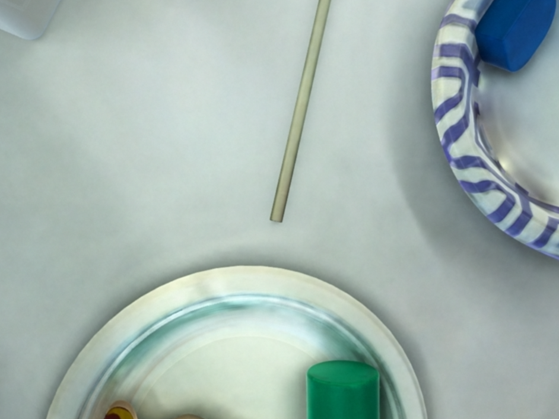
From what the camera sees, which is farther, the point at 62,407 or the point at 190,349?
the point at 190,349

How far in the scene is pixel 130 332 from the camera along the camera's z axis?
18.6cm

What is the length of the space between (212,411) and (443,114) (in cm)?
15.2

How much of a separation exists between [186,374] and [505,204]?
14.5cm

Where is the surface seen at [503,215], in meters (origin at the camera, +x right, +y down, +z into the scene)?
(0.088, 0.002, 0.192)

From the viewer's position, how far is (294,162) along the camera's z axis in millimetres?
214

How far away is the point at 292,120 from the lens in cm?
21.4

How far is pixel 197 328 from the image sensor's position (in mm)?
202

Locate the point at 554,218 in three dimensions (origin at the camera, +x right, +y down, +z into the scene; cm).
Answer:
(11.5, 0.4, 20.4)

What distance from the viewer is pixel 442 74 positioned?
19.5 cm

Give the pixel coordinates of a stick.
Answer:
(293, 140)

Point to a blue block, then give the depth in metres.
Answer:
(530, 2), 0.193 metres

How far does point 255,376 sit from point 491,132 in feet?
0.498

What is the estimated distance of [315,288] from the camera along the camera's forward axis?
197mm

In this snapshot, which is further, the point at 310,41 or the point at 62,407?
the point at 310,41

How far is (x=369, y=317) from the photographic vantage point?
7.88 inches

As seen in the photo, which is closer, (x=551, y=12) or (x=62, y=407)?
(x=62, y=407)

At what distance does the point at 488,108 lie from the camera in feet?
0.743

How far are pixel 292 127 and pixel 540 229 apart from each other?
10.8cm
